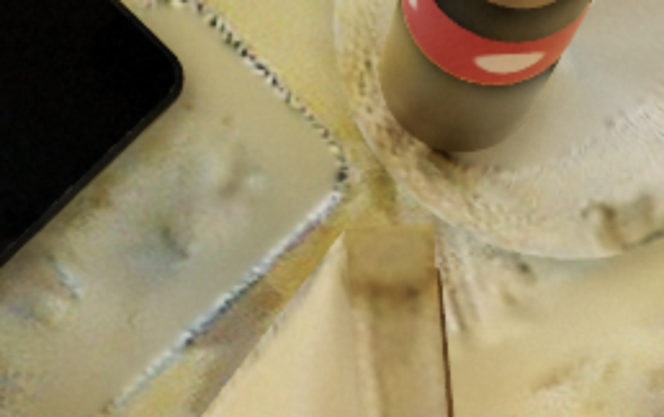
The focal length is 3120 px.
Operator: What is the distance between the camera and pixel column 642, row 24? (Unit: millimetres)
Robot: The range from the camera to pixel column 642, row 24 is 972 mm.
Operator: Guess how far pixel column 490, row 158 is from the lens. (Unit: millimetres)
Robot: Pixel column 490, row 158 is at a depth of 960 mm.
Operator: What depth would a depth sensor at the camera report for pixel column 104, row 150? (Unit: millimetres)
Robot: Along the camera's viewing axis, pixel column 104, row 150 is 948 mm out.
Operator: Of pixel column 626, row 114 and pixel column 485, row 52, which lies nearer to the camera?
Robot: In the comparison between pixel column 626, row 114 and pixel column 485, row 52, the closer to the camera is pixel column 485, row 52.
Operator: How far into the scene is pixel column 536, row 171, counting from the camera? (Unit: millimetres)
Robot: Pixel column 536, row 171 appears at a camera distance of 960 mm.
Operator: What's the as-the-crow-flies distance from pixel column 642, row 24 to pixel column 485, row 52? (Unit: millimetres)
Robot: The straight-line distance between pixel column 642, row 24 and pixel column 485, row 52 is 148 mm.
